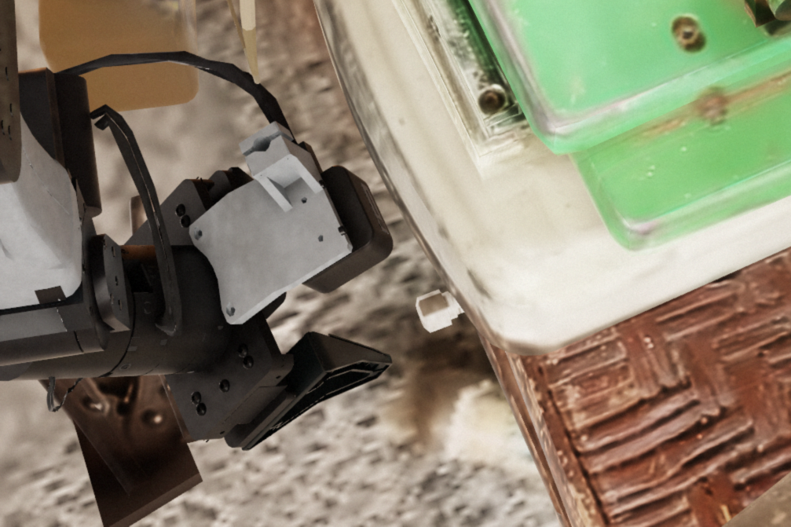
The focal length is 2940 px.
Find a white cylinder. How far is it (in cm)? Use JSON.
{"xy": [437, 309], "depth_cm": 146.7}
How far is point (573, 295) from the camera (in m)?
1.016
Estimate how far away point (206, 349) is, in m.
1.288
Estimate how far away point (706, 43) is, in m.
0.989
